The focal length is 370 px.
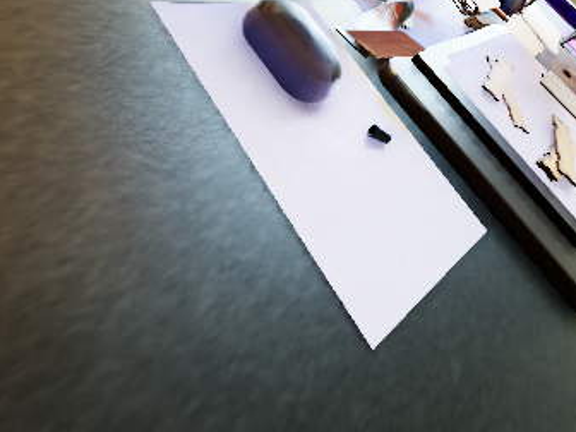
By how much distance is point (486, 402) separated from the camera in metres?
0.29

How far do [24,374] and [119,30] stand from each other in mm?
226

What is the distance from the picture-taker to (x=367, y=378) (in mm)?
240

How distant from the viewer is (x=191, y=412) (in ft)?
0.55

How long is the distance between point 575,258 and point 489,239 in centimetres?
9.5

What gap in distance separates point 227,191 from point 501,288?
0.867 feet

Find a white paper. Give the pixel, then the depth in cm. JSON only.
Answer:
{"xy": [381, 220], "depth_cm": 31.5}

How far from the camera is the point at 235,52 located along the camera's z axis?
11.94 inches

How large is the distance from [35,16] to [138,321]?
0.20m

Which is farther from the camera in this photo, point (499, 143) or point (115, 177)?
point (499, 143)

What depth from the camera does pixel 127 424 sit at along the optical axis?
14.9cm

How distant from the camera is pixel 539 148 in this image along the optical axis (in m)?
0.49

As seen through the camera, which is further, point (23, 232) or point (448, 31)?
point (448, 31)

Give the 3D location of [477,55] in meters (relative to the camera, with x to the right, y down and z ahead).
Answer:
(0.228, -0.210, 0.542)

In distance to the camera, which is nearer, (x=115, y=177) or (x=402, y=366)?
(x=115, y=177)

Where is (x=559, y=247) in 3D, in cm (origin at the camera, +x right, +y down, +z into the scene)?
(24.4, 2.8, 42.8)

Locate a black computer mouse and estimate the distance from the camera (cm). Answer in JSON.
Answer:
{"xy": [306, 71], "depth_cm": 30.2}

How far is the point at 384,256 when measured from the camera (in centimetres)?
29.8

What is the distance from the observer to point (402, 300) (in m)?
0.29
